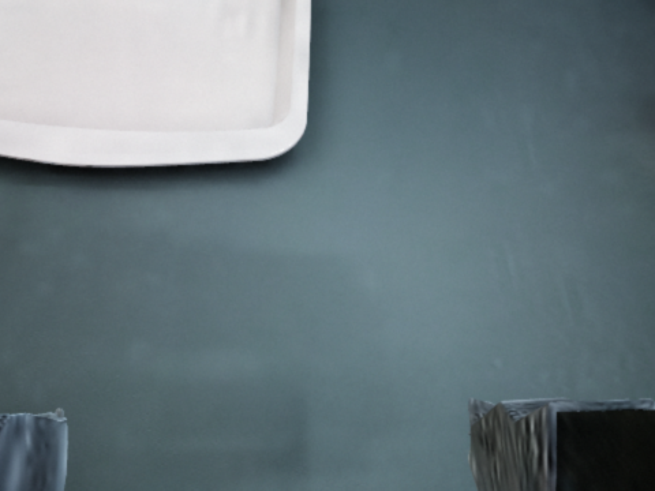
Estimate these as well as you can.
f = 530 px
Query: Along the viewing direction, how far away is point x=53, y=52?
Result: Around 19 centimetres.
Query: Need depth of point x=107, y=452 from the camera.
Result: Around 14 centimetres.
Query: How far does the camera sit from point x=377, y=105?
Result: Around 21 centimetres.
